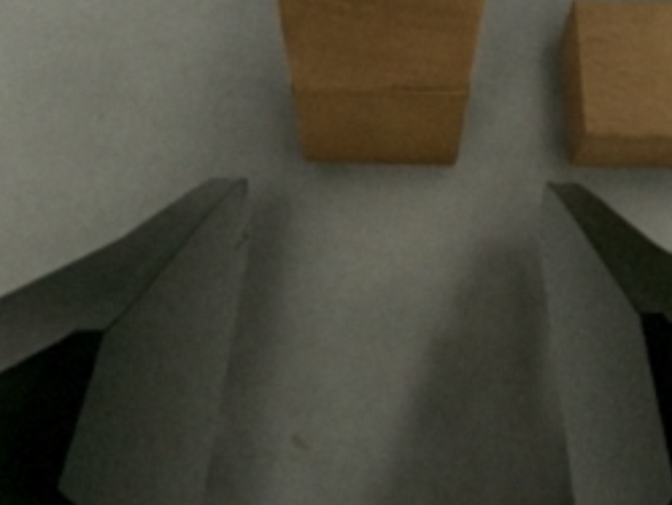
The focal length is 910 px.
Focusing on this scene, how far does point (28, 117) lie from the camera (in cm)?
18.5

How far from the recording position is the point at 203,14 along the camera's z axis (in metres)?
0.191

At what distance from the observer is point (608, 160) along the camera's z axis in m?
0.171

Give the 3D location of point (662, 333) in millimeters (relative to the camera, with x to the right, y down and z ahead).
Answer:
(33, 8, 88)

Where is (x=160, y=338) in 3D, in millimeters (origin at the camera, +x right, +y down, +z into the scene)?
(-20, 10, 109)

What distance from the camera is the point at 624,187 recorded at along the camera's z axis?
17.4 cm

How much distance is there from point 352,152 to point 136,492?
0.085 metres

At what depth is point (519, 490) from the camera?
157mm

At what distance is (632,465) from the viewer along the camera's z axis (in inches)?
3.79

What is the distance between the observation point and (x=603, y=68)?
0.541ft

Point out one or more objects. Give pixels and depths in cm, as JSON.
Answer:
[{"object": "wood cube", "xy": [381, 122], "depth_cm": 16.0}]

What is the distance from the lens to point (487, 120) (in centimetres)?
18.0
